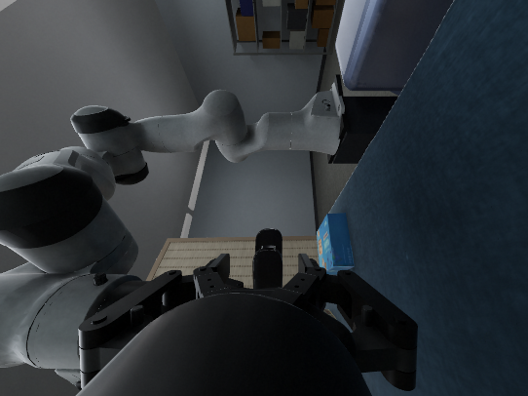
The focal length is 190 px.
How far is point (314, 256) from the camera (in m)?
1.210
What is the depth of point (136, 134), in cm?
53.9
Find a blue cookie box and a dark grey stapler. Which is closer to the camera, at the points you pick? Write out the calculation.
Blue cookie box: at (326, 235), depth ~ 51.0 cm
Dark grey stapler: at (273, 261), depth ~ 16.6 cm
Comparison: 16.6 < 51.0
Answer: dark grey stapler
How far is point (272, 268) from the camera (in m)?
0.166
